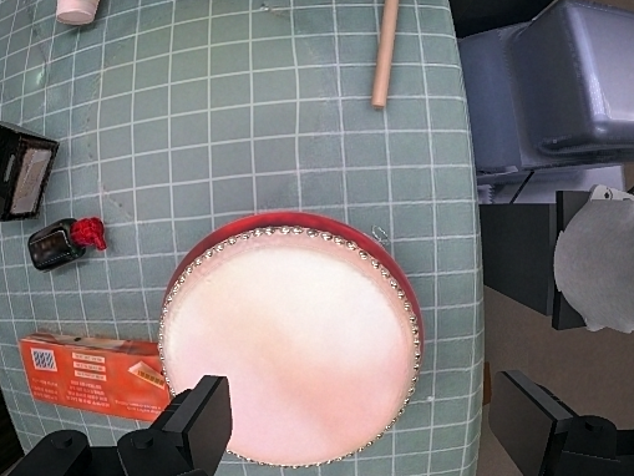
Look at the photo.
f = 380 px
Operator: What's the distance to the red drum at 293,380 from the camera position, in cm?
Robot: Looks like 28.4 centimeters.
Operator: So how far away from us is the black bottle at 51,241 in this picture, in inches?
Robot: Depth: 14.6 inches.
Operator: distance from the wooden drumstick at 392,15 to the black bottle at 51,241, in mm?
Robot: Roughly 462 millimeters in a straight line.
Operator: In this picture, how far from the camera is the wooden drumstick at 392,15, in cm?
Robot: Depth: 37.0 centimeters.
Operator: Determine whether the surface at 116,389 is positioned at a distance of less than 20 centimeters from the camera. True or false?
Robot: false
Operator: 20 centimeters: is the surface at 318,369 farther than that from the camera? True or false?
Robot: true
